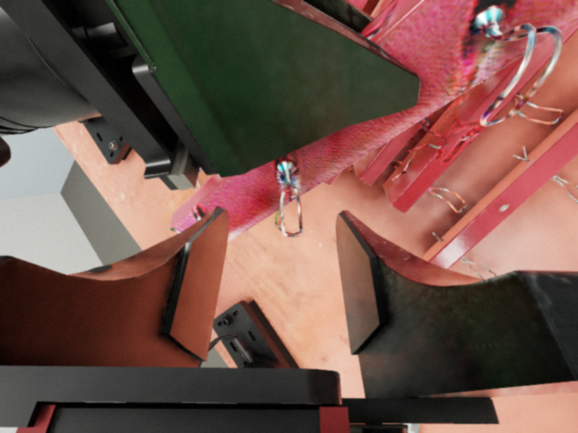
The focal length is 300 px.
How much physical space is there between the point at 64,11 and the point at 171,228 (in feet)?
0.494

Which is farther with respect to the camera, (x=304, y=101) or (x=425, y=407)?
(x=304, y=101)

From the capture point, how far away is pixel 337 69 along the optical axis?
0.101 metres

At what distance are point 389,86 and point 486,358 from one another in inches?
3.70

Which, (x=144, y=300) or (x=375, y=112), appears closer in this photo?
(x=144, y=300)

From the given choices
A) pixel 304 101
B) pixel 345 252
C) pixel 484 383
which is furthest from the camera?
pixel 345 252

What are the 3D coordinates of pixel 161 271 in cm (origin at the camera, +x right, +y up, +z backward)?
(-3.4, -1.5, -8.0)

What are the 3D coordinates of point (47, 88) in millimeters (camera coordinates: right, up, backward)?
(-77, 41, -96)

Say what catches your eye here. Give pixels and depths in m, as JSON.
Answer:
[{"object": "red bar", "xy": [544, 164], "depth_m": 0.201}]

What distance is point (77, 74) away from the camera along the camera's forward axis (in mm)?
82

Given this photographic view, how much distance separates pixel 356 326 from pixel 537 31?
10.4cm

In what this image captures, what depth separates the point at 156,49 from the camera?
0.080m

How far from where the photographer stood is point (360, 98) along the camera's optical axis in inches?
4.38

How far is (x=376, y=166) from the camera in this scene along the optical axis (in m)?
0.251

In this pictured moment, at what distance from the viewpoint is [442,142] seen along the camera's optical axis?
22.5 centimetres

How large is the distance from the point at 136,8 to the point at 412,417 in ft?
0.382

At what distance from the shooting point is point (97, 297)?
54 mm

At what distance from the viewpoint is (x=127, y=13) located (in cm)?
7.2
